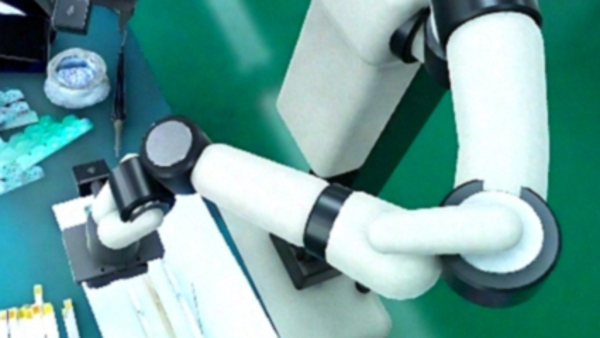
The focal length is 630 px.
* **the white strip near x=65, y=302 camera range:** 79.2cm.
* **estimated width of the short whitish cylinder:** 10.5cm.
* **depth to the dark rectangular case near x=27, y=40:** 101.9cm.
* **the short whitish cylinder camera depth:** 99.6cm.
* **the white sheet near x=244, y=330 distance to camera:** 80.5cm.
